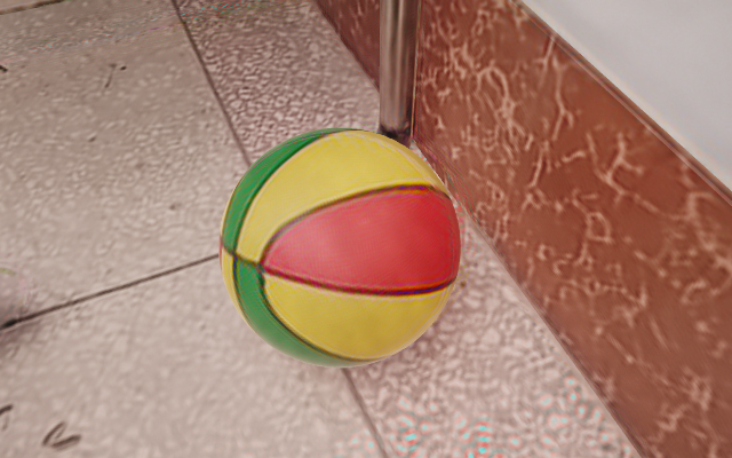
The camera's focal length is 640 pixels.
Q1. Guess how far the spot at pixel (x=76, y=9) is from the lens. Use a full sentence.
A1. The distance from the camera to the spot at pixel (x=76, y=9) is 38.4 inches.

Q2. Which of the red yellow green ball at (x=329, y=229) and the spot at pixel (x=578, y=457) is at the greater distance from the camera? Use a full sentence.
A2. Of the red yellow green ball at (x=329, y=229) and the spot at pixel (x=578, y=457), the one with the larger depth is the spot at pixel (x=578, y=457).

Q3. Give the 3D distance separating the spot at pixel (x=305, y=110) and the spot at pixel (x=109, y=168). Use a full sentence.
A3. The distance separating the spot at pixel (x=305, y=110) and the spot at pixel (x=109, y=168) is roughly 9.8 inches.

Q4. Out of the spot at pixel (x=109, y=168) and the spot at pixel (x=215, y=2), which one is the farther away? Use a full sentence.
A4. Comparing the spot at pixel (x=215, y=2) and the spot at pixel (x=109, y=168), the more distant object is the spot at pixel (x=215, y=2).

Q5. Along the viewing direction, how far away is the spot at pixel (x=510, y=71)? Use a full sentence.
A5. The photo places the spot at pixel (x=510, y=71) at a depth of 21.7 inches.

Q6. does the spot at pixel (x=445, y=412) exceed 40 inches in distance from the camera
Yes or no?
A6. no

